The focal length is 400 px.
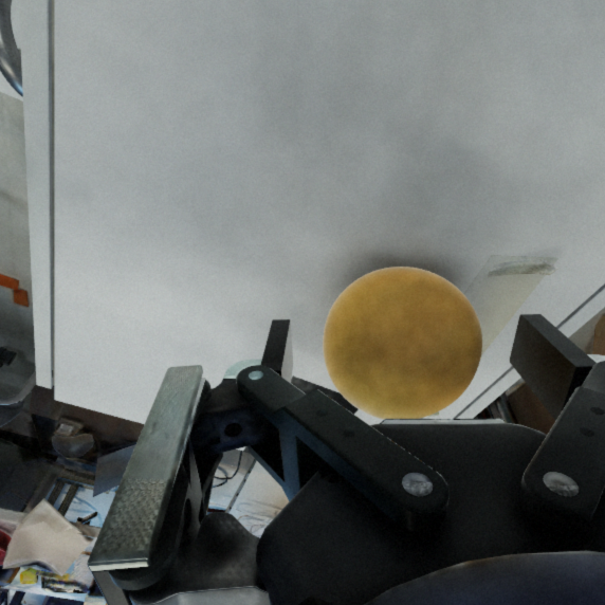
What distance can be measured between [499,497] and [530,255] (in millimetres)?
132

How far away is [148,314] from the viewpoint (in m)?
0.207

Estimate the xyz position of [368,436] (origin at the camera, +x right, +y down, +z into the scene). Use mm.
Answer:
(14, 29, 84)

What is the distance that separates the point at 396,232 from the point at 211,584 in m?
0.145

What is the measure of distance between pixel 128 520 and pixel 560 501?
75mm

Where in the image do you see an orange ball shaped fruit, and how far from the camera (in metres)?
[407,319], 0.141 metres

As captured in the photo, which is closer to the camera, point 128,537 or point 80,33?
point 128,537

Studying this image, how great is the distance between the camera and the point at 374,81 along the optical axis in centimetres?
14.3

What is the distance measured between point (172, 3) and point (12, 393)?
185.5 cm

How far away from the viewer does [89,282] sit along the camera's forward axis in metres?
0.197

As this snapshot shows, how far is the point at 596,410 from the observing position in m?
0.087

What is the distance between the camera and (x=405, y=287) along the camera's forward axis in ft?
0.485

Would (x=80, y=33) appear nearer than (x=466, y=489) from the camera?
No

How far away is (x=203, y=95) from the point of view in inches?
5.80

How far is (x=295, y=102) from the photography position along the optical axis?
0.147 metres

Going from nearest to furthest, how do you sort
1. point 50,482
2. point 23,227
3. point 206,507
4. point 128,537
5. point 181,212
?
point 128,537 < point 206,507 < point 181,212 < point 23,227 < point 50,482

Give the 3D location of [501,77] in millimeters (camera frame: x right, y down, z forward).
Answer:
(66, -73, 141)

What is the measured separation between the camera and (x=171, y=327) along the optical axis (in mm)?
211
